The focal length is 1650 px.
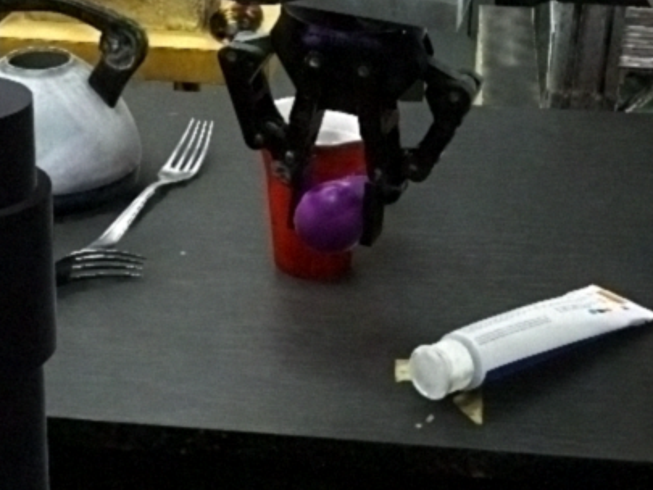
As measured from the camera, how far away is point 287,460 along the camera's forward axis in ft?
2.92

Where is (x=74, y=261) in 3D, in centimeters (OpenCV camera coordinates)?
(-15.6, 1.0, 101.7)

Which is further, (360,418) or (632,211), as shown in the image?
(632,211)

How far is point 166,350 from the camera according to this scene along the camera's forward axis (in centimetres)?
95.8

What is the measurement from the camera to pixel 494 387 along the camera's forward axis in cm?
93.7

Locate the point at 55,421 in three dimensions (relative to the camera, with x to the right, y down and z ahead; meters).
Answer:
(-0.147, 0.096, 0.890)

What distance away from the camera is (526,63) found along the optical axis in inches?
63.92

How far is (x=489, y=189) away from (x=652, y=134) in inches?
6.72

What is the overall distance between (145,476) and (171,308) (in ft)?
0.43

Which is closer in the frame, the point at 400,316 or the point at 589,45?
the point at 400,316

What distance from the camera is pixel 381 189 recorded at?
876 mm

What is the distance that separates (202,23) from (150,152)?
206 millimetres

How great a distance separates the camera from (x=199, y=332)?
979 mm

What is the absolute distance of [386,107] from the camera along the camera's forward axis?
85.5 centimetres

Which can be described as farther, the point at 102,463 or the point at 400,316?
the point at 400,316

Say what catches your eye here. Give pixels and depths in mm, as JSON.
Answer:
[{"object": "purple toy eggplant", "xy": [336, 210], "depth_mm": 876}, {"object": "gray kettle", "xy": [86, 155], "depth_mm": 1101}, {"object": "silver fork", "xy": [118, 232], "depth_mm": 1093}]

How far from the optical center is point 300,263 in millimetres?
1037

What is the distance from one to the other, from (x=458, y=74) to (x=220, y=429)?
226mm
